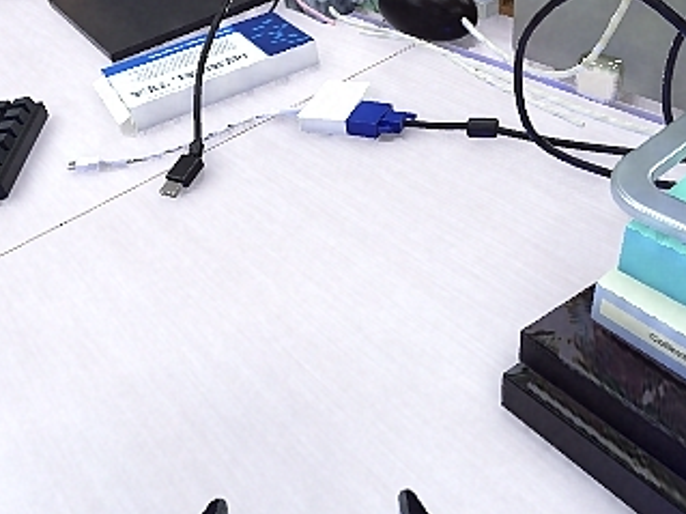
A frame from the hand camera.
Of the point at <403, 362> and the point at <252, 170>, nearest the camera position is the point at <403, 362>.
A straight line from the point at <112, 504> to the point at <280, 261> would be 0.18 m long.
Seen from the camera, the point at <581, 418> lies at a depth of 0.29 m.
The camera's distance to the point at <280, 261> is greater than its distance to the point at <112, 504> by 0.12 m.
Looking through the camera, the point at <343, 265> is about 0.42 m away.
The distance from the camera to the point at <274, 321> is 0.39 m.
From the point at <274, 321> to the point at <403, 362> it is 0.08 m.
